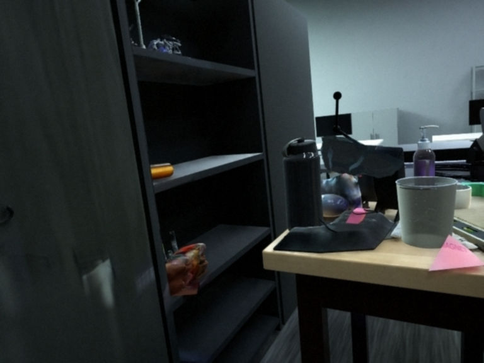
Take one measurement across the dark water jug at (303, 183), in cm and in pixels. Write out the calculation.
Physical size ≈ 8.1 cm
Edge pixels: (284, 185), (320, 182)
Size in pixels = √((320 - 284)² + (185 - 182)²) = 36 px
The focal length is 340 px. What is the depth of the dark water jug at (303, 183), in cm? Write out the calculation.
Distance from the camera = focal length × physical size / size in pixels = 340 × 8.1 / 36 = 76.5 cm
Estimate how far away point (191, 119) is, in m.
1.85
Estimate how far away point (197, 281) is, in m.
1.34
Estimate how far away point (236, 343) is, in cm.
182.1
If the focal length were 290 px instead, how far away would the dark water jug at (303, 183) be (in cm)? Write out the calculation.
Distance from the camera = focal length × physical size / size in pixels = 290 × 8.1 / 36 = 65.2 cm
